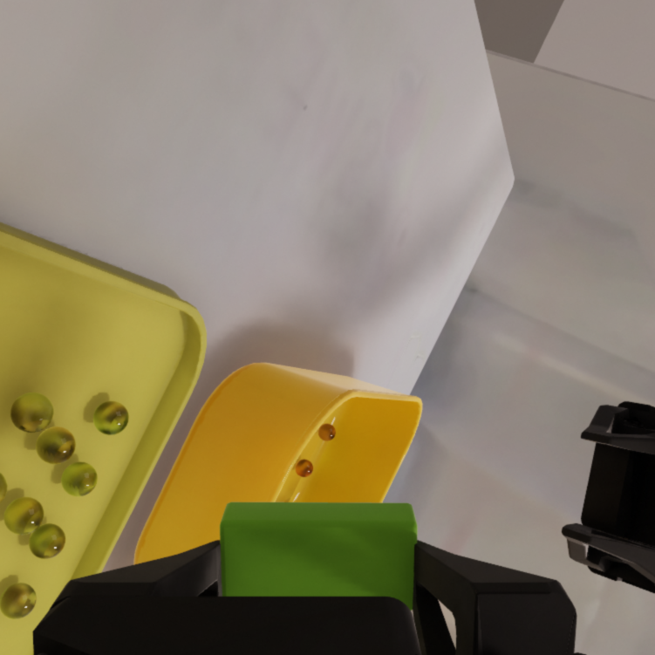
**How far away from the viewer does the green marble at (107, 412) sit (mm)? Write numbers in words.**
Two hundred fifty-three millimetres

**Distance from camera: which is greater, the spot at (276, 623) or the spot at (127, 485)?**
The spot at (127, 485)

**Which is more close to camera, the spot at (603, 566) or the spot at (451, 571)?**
The spot at (451, 571)

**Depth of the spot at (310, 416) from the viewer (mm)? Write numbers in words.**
Three hundred ten millimetres

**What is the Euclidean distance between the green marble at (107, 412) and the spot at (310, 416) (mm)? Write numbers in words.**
Ninety-five millimetres

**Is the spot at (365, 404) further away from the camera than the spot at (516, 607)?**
Yes

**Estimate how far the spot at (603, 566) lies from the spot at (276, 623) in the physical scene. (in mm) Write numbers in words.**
Two hundred ninety-eight millimetres

